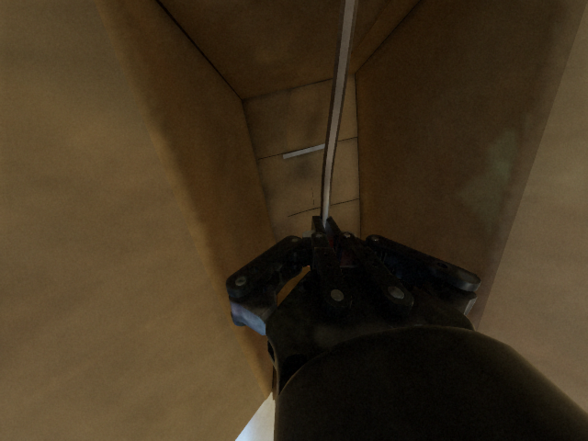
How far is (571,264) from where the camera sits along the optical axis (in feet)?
0.340

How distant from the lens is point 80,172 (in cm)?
7.1

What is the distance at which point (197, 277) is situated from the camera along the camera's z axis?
11.1 centimetres

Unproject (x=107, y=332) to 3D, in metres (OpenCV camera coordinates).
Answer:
(-0.093, 0.056, 0.086)

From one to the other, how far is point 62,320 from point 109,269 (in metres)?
0.025

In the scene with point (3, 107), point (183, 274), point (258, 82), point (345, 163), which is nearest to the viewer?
point (3, 107)

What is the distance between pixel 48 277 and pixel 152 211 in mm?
43

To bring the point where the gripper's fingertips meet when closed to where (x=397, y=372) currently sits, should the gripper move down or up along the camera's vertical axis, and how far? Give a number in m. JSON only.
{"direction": "down", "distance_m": 0.024}

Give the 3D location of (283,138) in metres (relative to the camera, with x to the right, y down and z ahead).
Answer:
(-0.020, -0.156, 0.326)

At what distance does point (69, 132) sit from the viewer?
68 millimetres

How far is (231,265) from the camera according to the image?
0.140 meters

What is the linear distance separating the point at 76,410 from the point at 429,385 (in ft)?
0.497

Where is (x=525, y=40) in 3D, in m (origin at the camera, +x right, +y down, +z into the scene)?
(0.127, -0.099, 0.095)

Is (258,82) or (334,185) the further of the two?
(334,185)

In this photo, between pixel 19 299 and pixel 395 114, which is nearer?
pixel 19 299

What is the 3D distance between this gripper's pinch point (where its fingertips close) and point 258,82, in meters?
0.228

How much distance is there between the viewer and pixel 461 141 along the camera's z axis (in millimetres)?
138

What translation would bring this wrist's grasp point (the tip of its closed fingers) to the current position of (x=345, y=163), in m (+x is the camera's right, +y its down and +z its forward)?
(0.079, -0.122, 0.179)

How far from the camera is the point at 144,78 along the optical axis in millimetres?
82

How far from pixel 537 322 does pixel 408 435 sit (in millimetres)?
191

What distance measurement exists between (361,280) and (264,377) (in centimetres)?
16.4

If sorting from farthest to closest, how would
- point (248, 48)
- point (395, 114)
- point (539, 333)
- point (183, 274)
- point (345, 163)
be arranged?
point (345, 163), point (395, 114), point (248, 48), point (539, 333), point (183, 274)

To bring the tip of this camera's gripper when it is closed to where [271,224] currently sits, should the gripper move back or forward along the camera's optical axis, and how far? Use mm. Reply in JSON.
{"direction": "forward", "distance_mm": 219}

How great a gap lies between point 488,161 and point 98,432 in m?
0.284

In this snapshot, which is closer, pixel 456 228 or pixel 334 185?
pixel 456 228

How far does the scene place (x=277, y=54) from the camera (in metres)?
0.187

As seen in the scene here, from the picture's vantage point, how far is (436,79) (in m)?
0.149
